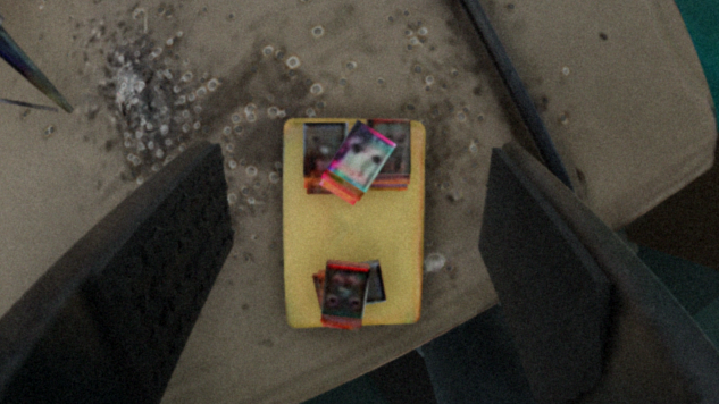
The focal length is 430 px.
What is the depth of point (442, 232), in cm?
13.1
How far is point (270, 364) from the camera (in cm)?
14.2
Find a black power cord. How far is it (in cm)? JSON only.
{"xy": [478, 16], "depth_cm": 10.4}
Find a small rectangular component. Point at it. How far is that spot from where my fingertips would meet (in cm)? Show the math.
Where the fingertips would meet: pixel (355, 194), depth ≈ 9.2 cm
Small rectangular component: pixel (343, 312), depth ≈ 11.9 cm
Ahead = object depth − fingertip depth = 11.9 − 9.2 = 2.7 cm
Right of the fingertips ≈ -0.3 cm
Down from the fingertips ≈ 2.9 cm
Total distance = √(ahead² + right² + down²) = √(2.7² + (-0.3)² + 2.9²) = 4.0 cm
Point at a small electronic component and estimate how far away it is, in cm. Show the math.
Location: (369, 150)
Edges: (336, 195), (376, 132)
Size in the image = √((376 − 336)² + (195 − 132)²) = 75 px
Physical size ≈ 1.9 cm
Distance from the camera = focal length × physical size / size in the image = 430 × 1.9 / 75 = 10.9 cm
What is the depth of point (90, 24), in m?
0.11
